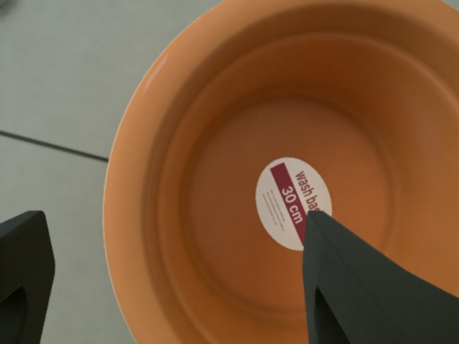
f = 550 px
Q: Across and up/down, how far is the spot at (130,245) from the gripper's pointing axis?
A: left 45 millimeters, down 127 millimeters
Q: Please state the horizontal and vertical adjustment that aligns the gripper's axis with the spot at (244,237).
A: right 22 millimeters, down 205 millimeters
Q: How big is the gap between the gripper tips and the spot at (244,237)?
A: 335 millimeters
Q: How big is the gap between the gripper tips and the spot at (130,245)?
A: 208 millimeters
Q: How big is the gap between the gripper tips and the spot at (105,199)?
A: 212 millimeters
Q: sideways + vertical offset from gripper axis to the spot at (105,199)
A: left 60 millimeters, down 107 millimeters
